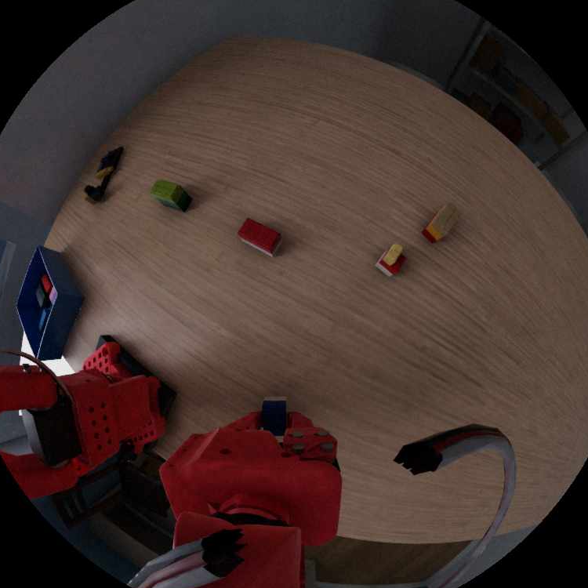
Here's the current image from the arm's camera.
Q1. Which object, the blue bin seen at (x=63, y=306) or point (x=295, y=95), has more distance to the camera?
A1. point (x=295, y=95)

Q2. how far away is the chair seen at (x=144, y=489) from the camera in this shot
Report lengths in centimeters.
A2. 55.2

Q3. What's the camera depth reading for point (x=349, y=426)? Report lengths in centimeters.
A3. 17.4

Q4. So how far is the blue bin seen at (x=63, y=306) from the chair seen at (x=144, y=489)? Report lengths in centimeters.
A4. 93.9

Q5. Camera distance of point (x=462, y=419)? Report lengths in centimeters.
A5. 17.0

